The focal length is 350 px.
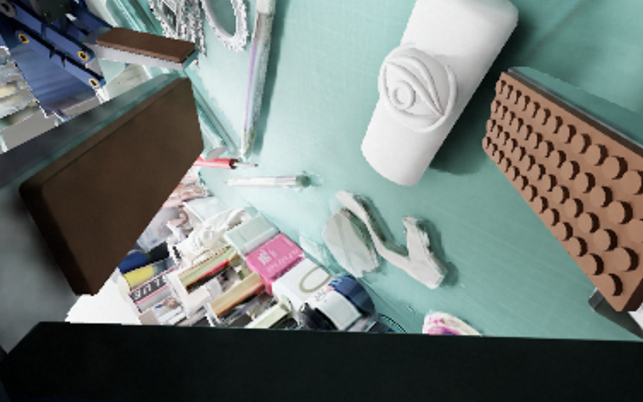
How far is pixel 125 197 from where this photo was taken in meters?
0.06

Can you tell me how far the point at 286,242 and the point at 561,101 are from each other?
22.3 cm

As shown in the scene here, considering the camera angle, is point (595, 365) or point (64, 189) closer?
point (595, 365)

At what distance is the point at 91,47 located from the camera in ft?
0.66

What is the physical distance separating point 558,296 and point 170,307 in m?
0.38

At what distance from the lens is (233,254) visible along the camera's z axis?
27.1 centimetres

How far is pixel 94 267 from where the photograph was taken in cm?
5.3

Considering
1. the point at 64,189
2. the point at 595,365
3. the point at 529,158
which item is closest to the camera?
the point at 595,365

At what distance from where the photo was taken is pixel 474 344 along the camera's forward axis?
0.077 ft

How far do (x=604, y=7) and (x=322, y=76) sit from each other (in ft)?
0.33

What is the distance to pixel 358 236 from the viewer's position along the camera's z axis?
19.1 centimetres

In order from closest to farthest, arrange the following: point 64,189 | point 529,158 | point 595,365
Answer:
point 595,365, point 64,189, point 529,158

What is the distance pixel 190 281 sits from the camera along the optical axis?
0.25m

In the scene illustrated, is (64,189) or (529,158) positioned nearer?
(64,189)

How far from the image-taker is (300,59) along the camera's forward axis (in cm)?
16.1

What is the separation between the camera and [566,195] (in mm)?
61

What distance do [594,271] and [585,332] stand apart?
0.09m

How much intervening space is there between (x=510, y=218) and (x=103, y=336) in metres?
0.12

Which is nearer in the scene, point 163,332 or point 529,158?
point 163,332

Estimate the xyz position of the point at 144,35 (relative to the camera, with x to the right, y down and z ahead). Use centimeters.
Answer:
(-10.9, -10.3, 20.8)

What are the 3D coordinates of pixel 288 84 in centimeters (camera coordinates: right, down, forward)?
(-1.8, -6.0, 17.8)

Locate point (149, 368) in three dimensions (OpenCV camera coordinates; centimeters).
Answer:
(-1.1, 1.0, 2.2)
